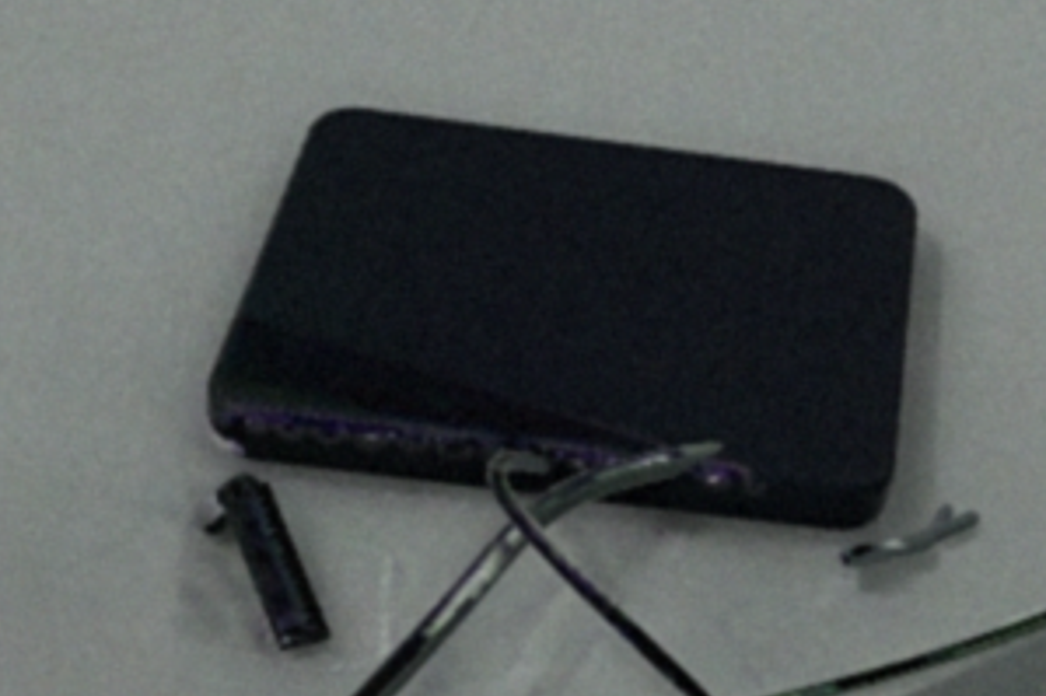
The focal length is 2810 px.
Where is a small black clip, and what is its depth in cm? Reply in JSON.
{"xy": [278, 596], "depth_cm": 62.6}
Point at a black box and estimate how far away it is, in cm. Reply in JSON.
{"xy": [463, 232], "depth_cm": 72.6}
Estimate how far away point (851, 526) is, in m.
0.681
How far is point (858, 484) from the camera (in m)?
0.675
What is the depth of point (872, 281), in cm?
73.8
